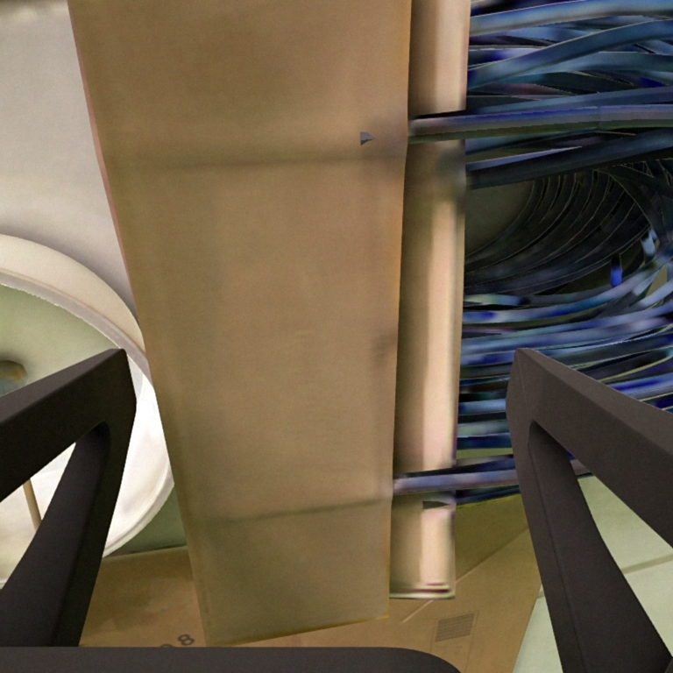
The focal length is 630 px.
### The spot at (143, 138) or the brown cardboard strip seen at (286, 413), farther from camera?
brown cardboard strip seen at (286, 413)

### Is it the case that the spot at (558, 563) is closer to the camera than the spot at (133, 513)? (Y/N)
Y

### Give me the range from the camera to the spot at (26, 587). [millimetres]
95

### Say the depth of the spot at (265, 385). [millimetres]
117

